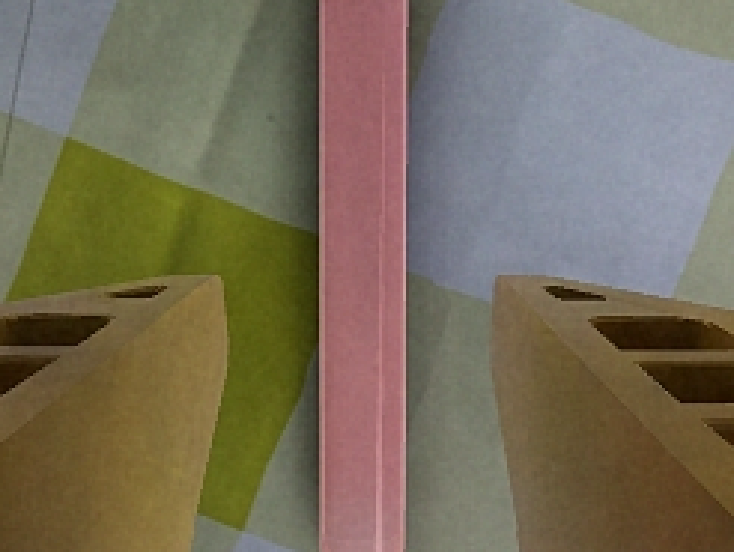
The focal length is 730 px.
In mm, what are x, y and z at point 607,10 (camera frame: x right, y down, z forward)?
(42, -46, 119)

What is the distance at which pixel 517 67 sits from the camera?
12.1 centimetres

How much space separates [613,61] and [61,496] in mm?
106

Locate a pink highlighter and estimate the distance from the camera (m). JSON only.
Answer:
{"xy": [359, 61], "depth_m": 0.109}

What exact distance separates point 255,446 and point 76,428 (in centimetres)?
8.2

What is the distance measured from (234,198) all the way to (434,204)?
0.04 metres

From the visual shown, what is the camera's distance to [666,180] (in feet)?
0.41

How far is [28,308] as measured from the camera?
0.241 feet

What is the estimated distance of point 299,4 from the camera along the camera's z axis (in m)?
0.12

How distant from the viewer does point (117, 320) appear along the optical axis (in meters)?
0.07

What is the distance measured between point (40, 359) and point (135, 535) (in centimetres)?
1.9

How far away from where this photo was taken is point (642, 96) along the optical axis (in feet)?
0.40

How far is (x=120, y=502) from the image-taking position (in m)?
0.06

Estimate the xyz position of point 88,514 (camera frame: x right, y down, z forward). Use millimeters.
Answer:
(-21, 17, 58)

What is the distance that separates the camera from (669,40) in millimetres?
120
